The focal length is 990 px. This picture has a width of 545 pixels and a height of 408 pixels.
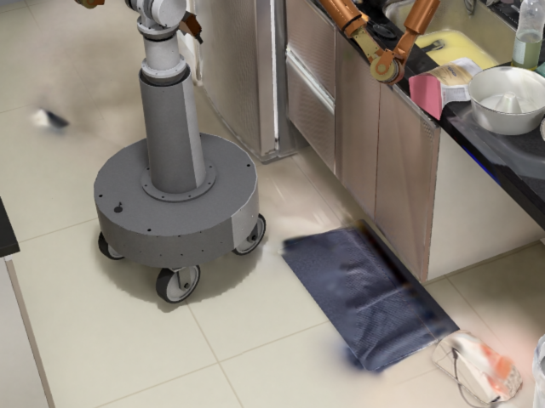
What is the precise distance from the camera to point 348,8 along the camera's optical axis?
246.9 centimetres

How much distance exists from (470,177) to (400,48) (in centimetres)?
53.8

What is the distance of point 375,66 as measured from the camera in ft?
7.934

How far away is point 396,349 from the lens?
3145 millimetres

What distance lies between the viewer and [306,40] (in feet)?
11.008

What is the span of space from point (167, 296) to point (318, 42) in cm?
96.9

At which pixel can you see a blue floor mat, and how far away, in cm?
(381, 301), 330.5 cm

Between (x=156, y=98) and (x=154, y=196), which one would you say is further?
(x=154, y=196)

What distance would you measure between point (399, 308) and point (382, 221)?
0.302m

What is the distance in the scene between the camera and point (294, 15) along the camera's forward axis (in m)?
3.388

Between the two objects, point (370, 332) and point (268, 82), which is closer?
point (370, 332)

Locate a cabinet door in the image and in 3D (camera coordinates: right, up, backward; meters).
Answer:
(395, 178), at (0.374, 0.079, -3.020)

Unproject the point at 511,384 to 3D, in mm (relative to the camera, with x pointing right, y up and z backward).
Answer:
(724, -549, -3012)

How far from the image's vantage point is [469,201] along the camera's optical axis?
293.5cm

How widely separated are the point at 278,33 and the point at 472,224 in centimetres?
104.0

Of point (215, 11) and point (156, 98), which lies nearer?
point (156, 98)

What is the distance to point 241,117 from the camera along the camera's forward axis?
12.736 ft

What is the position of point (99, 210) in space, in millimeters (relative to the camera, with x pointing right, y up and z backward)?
(-561, -21, -3215)

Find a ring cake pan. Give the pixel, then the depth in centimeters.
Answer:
[519, 102], 265.6 centimeters

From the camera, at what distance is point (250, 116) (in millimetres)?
3804
